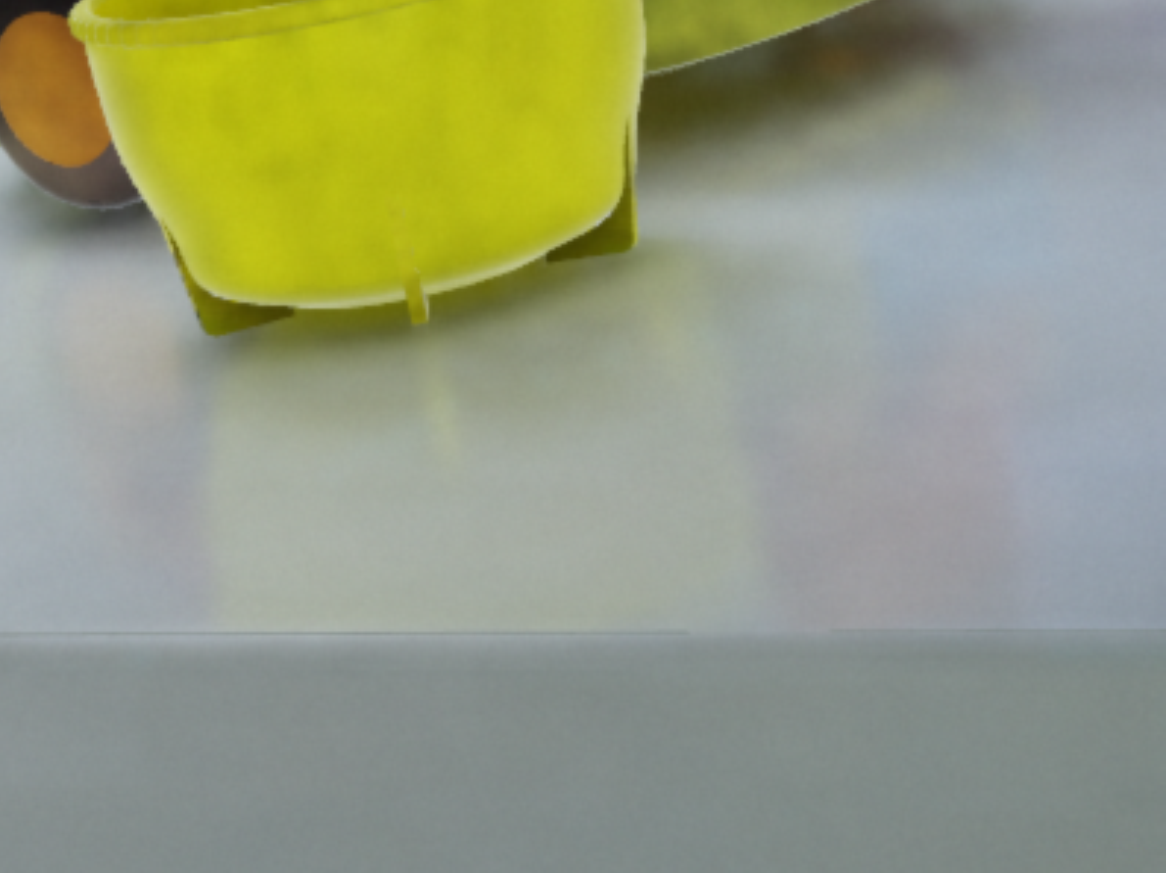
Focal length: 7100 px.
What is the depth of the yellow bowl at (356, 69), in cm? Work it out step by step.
True size ≈ 5.3 cm
Edge pixels: (124, 165), (642, 71)
Size in the image = √((642 − 124)² + (165 − 71)²) = 526 px
Depth = focal length × true size / size in the image = 7100 × 5.3 / 526 = 71.5 cm
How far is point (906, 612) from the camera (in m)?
0.558
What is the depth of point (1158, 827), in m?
0.538
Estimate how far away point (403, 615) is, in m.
0.595
